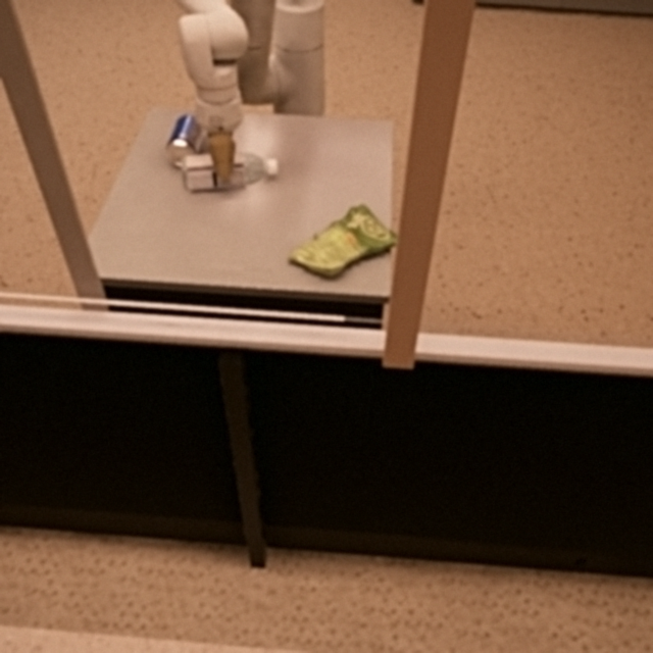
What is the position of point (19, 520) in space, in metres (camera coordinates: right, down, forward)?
(-0.814, 0.516, 1.832)

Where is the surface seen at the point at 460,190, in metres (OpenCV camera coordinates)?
(0.569, -0.577, 2.924)

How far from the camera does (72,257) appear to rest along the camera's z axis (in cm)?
112.3

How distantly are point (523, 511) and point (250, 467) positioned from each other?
0.62 metres

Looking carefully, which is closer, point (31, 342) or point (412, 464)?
point (31, 342)

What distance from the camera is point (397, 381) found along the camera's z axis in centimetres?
123.6

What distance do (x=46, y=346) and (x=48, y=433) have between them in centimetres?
29.9

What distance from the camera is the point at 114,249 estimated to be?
131.9cm

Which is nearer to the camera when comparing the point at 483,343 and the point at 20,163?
the point at 483,343

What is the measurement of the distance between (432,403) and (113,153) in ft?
7.58

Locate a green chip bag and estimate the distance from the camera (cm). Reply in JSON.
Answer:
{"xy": [350, 240], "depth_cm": 129.3}

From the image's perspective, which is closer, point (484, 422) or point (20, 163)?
point (484, 422)

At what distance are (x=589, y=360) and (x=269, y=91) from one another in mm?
1175

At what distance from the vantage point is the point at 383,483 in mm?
1501

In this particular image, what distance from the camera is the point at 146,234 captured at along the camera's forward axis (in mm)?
1351

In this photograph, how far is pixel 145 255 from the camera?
4.293ft

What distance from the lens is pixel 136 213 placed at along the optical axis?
139.3 centimetres

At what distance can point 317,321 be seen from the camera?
1326mm
